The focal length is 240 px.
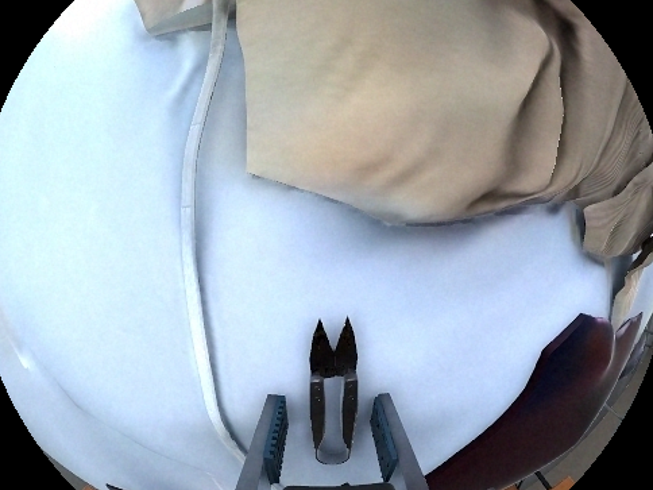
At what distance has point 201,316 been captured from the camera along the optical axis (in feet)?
0.305

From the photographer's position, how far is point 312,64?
0.203 feet

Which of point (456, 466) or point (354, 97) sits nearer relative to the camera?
point (354, 97)

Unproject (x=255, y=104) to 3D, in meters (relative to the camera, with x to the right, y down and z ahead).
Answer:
(-0.027, -0.053, 0.078)

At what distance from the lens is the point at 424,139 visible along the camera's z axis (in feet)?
0.211

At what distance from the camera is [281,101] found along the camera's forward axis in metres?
0.072

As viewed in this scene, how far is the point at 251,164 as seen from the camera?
88mm

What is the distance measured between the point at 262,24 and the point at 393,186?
82mm

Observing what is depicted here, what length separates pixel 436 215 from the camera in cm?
8.6

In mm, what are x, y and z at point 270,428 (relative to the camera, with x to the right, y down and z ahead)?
(-24, 78, 80)

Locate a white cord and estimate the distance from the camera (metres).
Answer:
(190, 247), 0.089 metres

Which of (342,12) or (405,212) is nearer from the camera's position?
(342,12)

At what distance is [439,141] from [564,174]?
0.068 metres

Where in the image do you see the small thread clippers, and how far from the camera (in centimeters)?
[320,343], 9.5 centimeters

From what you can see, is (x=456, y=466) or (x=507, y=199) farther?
(x=456, y=466)

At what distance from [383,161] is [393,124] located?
0.013 metres

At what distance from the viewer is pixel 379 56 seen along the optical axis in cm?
5.4

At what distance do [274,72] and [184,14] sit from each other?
8.2 centimetres

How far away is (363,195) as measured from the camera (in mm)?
86
